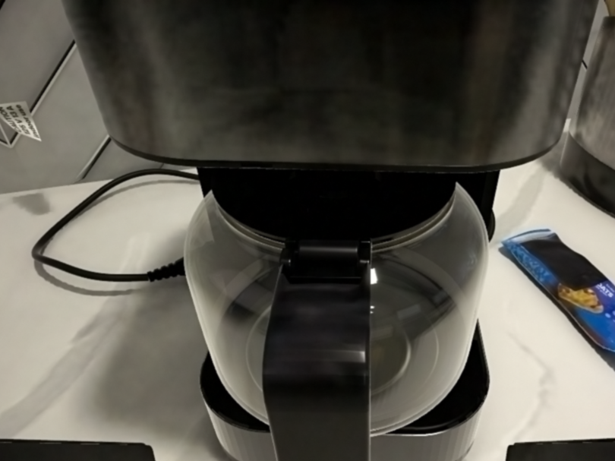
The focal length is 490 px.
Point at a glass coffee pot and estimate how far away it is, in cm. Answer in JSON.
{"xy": [299, 328], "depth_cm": 12.0}
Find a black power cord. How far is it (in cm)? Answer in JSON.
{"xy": [157, 273], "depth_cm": 33.8}
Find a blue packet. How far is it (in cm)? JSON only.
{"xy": [572, 286], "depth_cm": 34.0}
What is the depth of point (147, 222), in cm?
41.3
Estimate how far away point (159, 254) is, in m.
0.381
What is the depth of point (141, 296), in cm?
34.5
